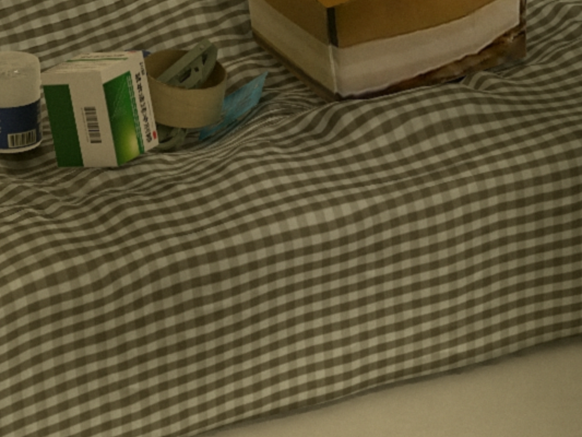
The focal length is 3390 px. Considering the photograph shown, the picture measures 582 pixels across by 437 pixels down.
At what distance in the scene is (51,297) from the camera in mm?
2871

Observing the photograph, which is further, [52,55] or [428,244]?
[52,55]

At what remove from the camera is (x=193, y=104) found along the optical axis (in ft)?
10.28

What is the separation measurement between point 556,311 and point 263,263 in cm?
31.7

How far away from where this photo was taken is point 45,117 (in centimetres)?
321.5

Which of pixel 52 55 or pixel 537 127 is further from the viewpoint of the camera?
pixel 52 55

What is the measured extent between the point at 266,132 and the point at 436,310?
0.734 feet

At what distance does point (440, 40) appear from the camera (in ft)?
10.42

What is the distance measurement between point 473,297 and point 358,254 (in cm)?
13.5

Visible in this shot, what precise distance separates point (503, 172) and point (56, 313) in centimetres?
43.6

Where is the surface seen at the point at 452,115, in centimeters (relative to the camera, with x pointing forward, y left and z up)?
(306.4, -14.6, 9.3)

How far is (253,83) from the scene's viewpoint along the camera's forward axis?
10.513ft

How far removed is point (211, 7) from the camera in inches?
131.18

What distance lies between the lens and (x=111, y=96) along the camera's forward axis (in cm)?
303.1

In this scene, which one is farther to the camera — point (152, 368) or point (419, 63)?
point (419, 63)

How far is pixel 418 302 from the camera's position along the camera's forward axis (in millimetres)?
3034

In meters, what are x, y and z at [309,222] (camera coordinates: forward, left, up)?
(2.956, -0.016, -0.003)
